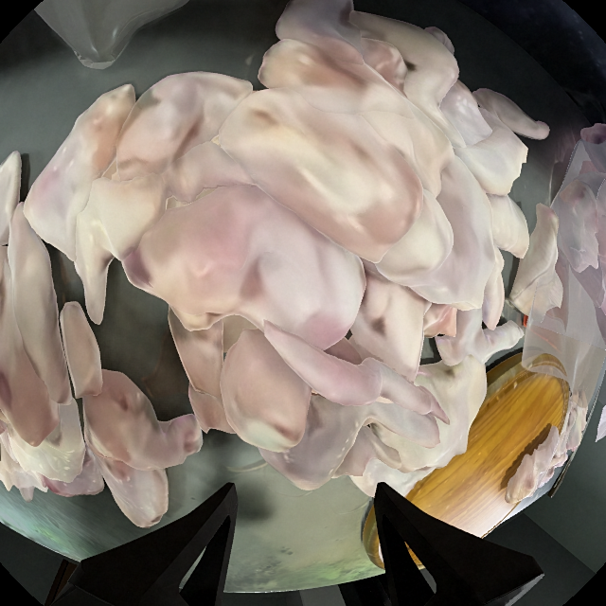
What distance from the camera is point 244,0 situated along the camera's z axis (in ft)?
0.358

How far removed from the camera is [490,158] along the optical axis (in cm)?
10.7

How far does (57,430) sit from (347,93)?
8.40 inches

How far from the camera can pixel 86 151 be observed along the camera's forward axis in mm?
89

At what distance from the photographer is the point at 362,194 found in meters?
0.074

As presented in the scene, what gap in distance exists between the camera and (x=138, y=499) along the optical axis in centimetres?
12.2

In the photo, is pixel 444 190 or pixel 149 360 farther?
pixel 149 360

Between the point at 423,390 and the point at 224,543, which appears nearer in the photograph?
the point at 224,543

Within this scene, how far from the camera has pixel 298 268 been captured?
0.290ft

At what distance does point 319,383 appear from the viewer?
0.267ft

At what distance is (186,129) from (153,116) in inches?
0.61

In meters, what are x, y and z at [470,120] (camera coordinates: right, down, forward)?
(0.106, -0.116, 0.125)

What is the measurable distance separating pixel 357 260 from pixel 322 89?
0.072 meters

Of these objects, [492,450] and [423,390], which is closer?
[423,390]

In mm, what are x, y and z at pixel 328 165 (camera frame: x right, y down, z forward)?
(8, -45, 81)

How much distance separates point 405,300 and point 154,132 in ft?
0.407

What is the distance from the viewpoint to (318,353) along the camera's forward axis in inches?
3.27
